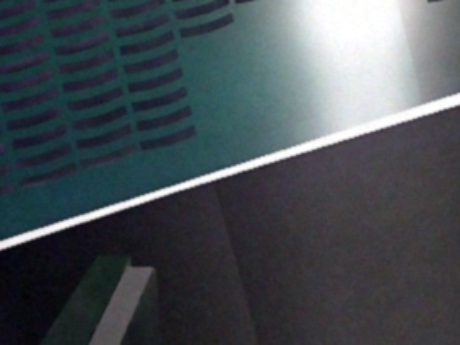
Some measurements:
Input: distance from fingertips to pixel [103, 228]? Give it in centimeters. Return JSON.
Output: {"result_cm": 17.4}
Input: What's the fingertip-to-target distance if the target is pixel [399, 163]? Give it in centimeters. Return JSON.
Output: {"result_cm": 15.7}
